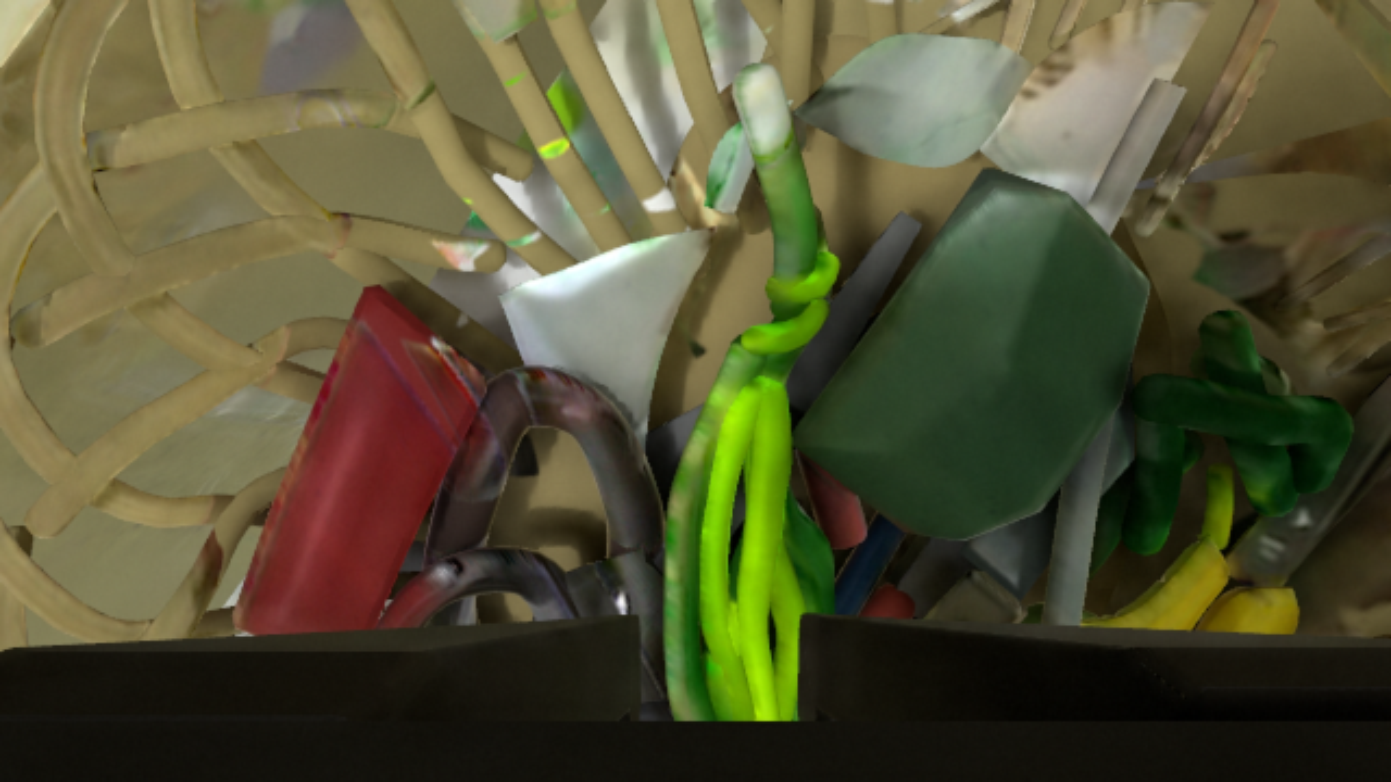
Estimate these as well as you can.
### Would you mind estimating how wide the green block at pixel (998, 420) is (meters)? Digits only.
0.044

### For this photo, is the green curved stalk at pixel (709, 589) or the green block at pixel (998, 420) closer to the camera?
green block

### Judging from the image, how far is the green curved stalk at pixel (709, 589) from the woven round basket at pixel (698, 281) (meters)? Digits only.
0.067

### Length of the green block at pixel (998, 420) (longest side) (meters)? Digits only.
0.066

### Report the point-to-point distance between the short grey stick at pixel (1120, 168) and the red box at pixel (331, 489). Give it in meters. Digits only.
0.167

